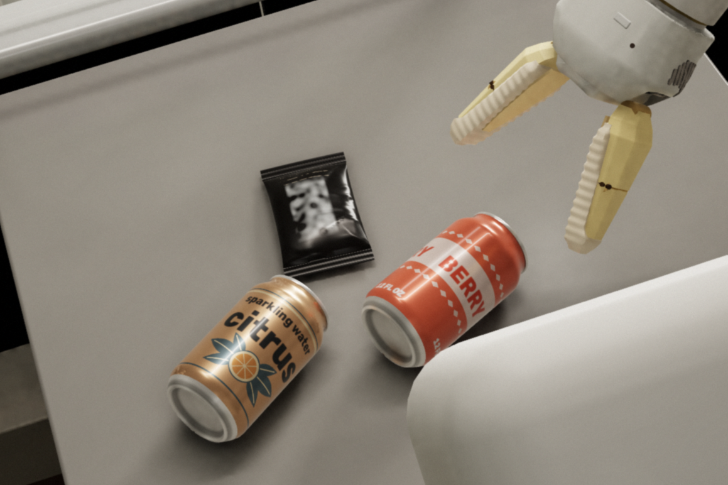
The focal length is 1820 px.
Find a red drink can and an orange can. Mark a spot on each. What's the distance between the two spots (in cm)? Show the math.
Red drink can: pixel (409, 325), depth ≈ 124.4 cm
Orange can: pixel (287, 320), depth ≈ 125.8 cm
Gap in the image plane ≈ 8.3 cm
Depth gap = 125.8 - 124.4 = 1.4 cm
Straight-line distance = √(gap in the image plane² + depth gap²) = √(8.3² + 1.4²) = 8.4 cm
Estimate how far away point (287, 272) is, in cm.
136.3
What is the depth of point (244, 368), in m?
1.23
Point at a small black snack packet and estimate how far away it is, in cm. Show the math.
Pixel: (309, 244)
Edge pixels: (275, 225), (356, 205)
Span in the image = √((356 - 275)² + (225 - 205)²) = 83 px
Physical span ≈ 6.4 cm
Depth = focal length · physical span / span in the image = 1820 · 6.4 / 83 = 140.3 cm
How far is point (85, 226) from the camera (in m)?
1.44
